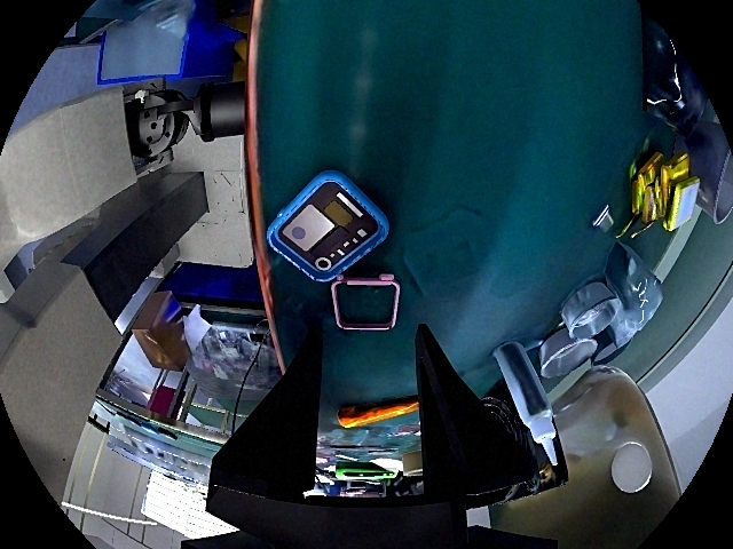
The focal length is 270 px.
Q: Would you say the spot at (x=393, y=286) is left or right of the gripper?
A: Going by the photo, right.
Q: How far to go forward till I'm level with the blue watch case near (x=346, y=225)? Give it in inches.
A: Approximately 1.0 in.
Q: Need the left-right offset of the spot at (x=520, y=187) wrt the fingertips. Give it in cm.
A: Should be 7.0 cm right.
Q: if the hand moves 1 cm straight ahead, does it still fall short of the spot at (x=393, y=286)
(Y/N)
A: Y
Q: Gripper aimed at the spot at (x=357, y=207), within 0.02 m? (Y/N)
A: N
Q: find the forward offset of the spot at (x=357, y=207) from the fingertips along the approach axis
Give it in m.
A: Still 0.027 m.
